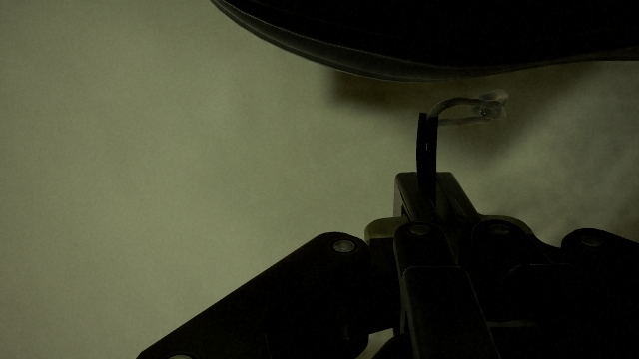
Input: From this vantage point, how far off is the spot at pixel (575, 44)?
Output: 127 mm.
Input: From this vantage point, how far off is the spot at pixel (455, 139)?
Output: 240 mm.
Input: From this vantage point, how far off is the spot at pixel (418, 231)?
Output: 128 mm.
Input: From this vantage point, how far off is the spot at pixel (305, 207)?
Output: 223 mm.
